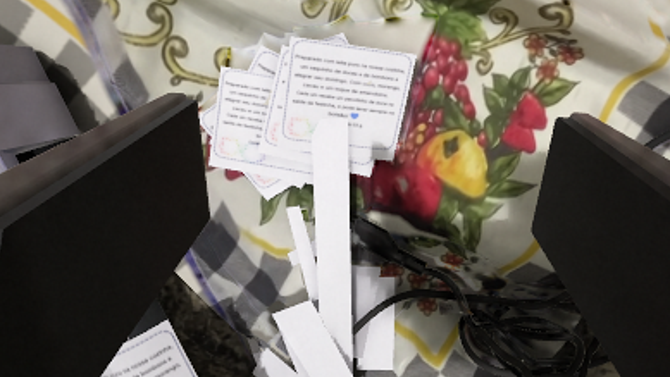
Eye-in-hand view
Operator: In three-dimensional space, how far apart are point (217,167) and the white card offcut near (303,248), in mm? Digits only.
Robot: 67
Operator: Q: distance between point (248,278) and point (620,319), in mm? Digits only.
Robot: 222
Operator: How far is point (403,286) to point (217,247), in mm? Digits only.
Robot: 111
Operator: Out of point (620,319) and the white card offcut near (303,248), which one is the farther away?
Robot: white card offcut near (303,248)
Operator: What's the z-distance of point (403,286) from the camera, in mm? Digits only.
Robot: 260
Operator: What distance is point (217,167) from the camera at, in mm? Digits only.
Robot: 247
